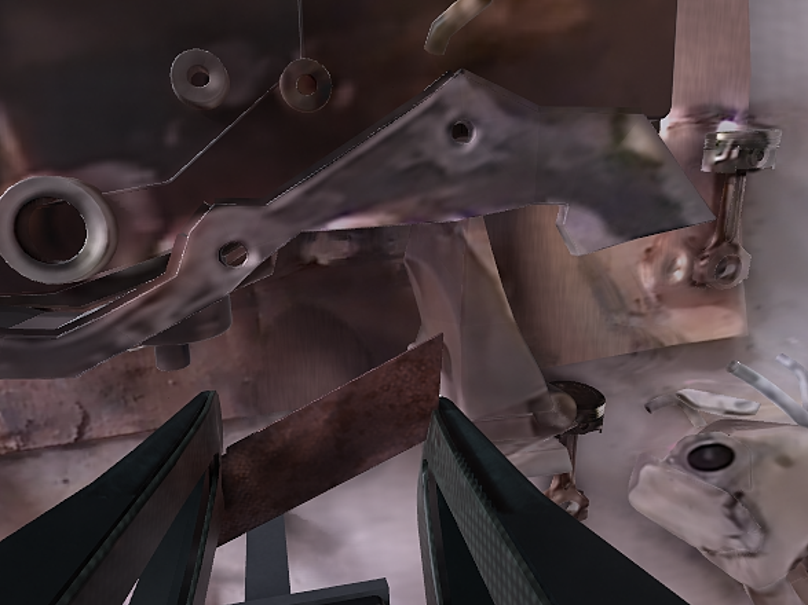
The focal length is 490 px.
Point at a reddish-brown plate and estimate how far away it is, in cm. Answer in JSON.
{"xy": [260, 494], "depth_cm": 9.6}
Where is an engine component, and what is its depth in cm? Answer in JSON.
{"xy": [721, 490], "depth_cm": 50.1}
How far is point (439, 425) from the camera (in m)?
0.086
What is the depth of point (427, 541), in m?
0.087
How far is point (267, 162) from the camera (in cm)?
12.8
